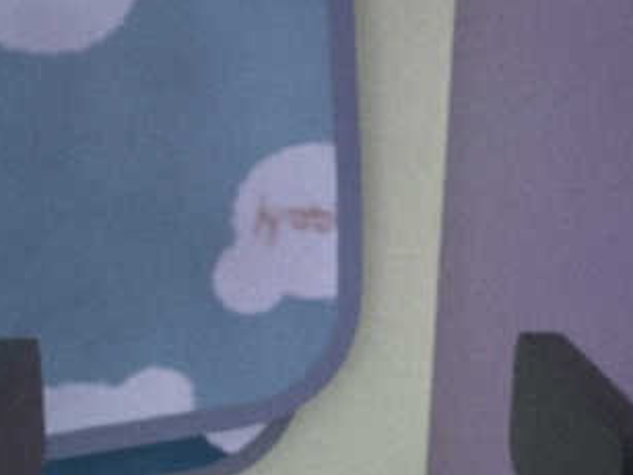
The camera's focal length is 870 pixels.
1. How far to go forward till I'm level with the spot at pixel (x=277, y=269)? Roughly is fine.
The spot at pixel (x=277, y=269) is 14cm ahead.
